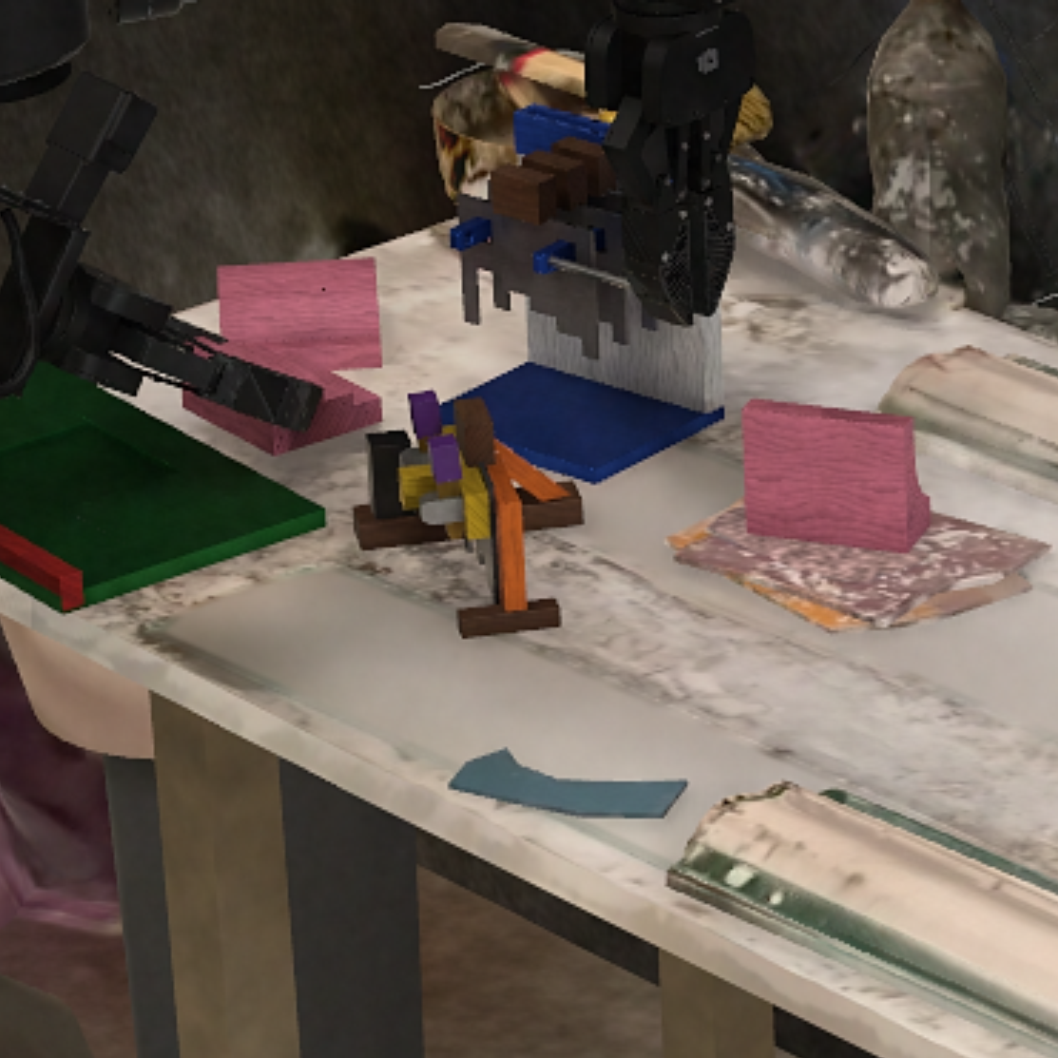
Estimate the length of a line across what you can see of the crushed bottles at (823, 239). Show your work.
Real size ~ 5.0 cm
Endpoints: (806, 273), (846, 197)
Apparent size = sqrt((846 - 806)**2 + (273 - 197)**2) = 86 px
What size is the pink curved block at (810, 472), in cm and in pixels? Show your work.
Real size ~ 9.4 cm
Endpoints: (744, 465), (920, 486)
Apparent size = sqrt((920 - 744)**2 + (486 - 465)**2) = 177 px
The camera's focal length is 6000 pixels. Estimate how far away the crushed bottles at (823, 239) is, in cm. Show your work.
Depth = focal length * real size / apparent size = 6000 * 5.0 / 86 = 348.8 cm
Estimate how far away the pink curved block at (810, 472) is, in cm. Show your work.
Depth = focal length * real size / apparent size = 6000 * 9.4 / 177 = 318.6 cm
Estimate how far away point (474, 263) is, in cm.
327.8
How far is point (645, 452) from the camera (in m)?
3.274
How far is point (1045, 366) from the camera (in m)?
3.354
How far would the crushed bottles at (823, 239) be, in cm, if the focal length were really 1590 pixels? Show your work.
Depth = focal length * real size / apparent size = 1590 * 5.0 / 86 = 92.4 cm
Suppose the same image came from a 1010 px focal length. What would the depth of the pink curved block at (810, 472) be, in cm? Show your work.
Depth = focal length * real size / apparent size = 1010 * 9.4 / 177 = 53.6 cm
